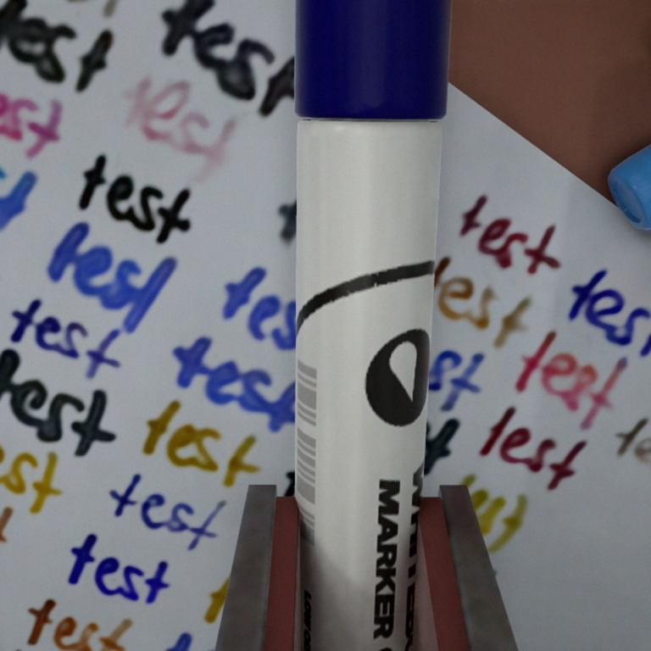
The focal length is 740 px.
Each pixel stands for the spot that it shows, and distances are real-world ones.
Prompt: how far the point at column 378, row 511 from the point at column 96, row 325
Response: 67 millimeters

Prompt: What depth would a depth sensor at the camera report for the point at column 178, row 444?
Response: 134 millimeters

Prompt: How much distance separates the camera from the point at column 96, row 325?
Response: 128 millimeters

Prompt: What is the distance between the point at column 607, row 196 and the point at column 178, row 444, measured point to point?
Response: 87 millimeters

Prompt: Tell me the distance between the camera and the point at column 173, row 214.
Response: 124 millimeters

